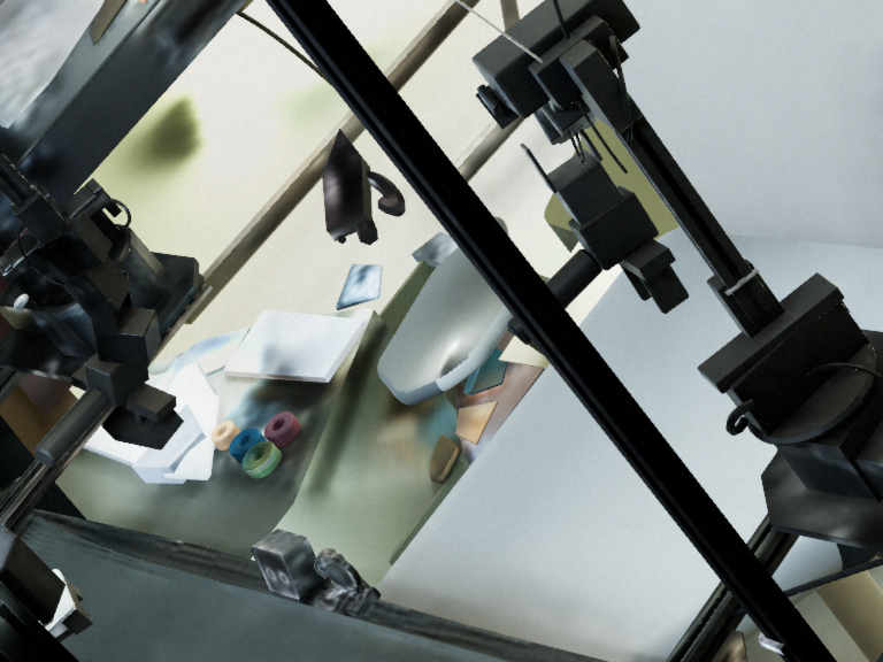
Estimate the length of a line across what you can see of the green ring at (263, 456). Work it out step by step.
Real size ~ 3.7 cm
Edge pixels: (247, 473), (275, 446)
Size in the image = sqrt((275 - 247)**2 + (473 - 446)**2) = 39 px
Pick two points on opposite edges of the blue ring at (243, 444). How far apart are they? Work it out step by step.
Real size ~ 3.5 cm
Edge pixels: (232, 455), (259, 431)
Size in the image = sqrt((259 - 232)**2 + (455 - 431)**2) = 36 px
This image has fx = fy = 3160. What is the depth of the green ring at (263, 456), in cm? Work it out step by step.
Depth = focal length * real size / size in the image = 3160 * 3.7 / 39 = 299.8 cm
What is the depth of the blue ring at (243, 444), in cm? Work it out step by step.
Depth = focal length * real size / size in the image = 3160 * 3.5 / 36 = 307.2 cm
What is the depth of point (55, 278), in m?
2.86
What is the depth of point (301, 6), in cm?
168.0
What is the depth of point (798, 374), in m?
2.13
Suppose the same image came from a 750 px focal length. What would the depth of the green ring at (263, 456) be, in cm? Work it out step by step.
Depth = focal length * real size / size in the image = 750 * 3.7 / 39 = 71.2 cm
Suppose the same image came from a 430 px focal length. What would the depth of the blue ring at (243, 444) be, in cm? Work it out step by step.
Depth = focal length * real size / size in the image = 430 * 3.5 / 36 = 41.8 cm
